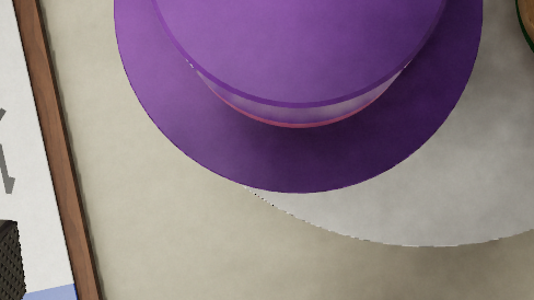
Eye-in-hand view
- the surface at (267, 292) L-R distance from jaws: 1.4cm to the left
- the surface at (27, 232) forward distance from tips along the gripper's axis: 19.7cm
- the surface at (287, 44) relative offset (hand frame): 0.3cm to the left, 1.8cm up, 4.1cm forward
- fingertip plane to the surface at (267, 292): 19.8cm
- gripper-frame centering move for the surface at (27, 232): 10.1cm to the left, 8.3cm down
